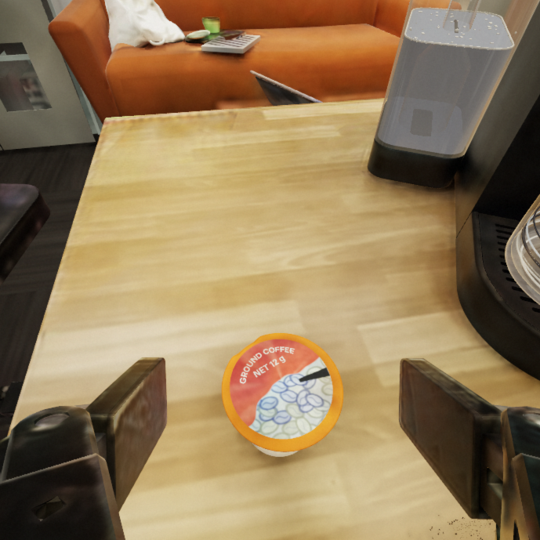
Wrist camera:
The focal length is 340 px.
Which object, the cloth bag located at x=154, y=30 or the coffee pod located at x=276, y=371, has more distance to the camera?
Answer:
the cloth bag
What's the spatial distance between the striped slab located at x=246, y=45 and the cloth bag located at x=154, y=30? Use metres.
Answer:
approximately 0.466 m
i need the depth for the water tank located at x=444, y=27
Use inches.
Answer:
approximately 9.1 in
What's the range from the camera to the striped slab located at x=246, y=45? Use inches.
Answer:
approximately 59.9 in
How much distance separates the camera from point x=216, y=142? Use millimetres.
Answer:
approximately 370 mm
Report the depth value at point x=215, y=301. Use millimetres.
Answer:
approximately 224 mm
